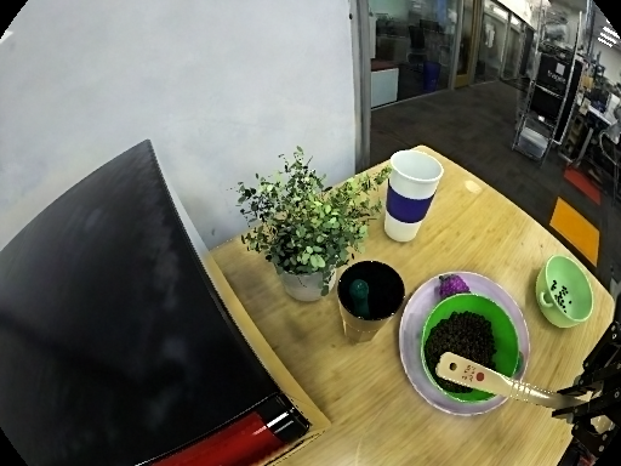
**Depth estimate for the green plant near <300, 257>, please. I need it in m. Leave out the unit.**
0.263

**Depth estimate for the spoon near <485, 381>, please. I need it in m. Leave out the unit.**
0.180

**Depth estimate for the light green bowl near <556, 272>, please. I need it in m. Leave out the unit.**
0.360

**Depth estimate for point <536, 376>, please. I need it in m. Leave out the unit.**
0.255

